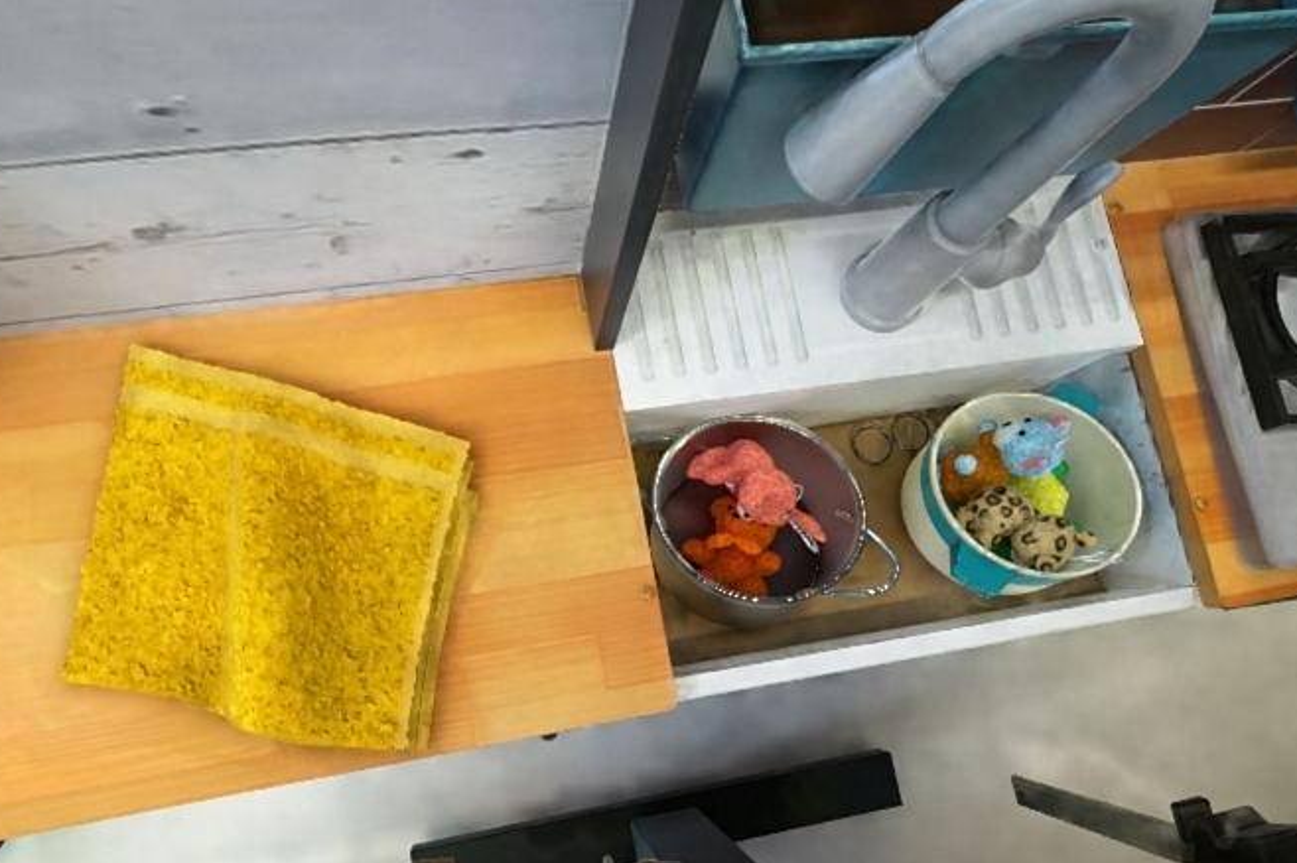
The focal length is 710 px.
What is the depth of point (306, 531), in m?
0.33
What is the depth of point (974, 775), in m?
0.96
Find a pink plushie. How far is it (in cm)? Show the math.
Pixel: (751, 477)
Opposite edges: (743, 519), (782, 471)
Apparent size = sqrt((782 - 743)^2 + (519 - 471)^2) = 62 px
Real size: about 3.7 cm
Distance = focal length * real size / apparent size = 710 * 3.7 / 62 = 42.4 cm
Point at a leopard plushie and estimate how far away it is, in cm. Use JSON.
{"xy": [1041, 536], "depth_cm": 41.5}
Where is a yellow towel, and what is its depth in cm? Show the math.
Pixel: (286, 503)
Opposite edges: (94, 518), (452, 594)
Apparent size = sqrt((452 - 94)^2 + (594 - 518)^2) = 366 px
Real size: about 17.7 cm
Distance = focal length * real size / apparent size = 710 * 17.7 / 366 = 34.3 cm
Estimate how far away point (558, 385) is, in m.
0.39
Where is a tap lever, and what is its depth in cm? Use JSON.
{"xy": [1089, 192], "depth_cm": 32.8}
